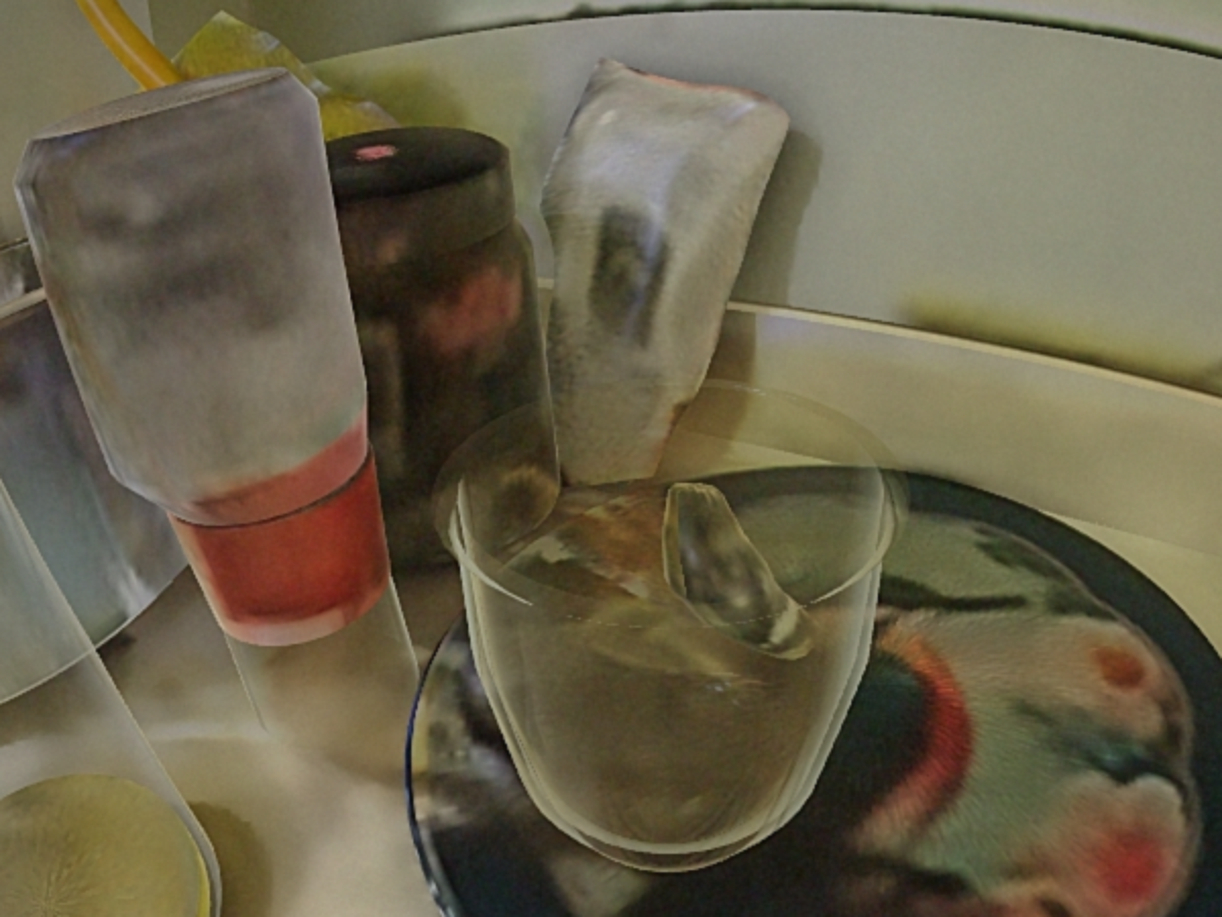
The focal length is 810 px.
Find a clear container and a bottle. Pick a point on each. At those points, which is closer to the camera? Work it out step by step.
Clear container: at (693, 508), depth ≈ 16.0 cm
Bottle: at (233, 375), depth ≈ 12.9 cm
Depths: 12.9 < 16.0
Closer: bottle
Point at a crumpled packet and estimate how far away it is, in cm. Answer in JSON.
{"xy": [636, 302], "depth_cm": 25.0}
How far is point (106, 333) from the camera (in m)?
0.119
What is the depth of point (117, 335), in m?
0.119
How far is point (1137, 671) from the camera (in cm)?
16.5
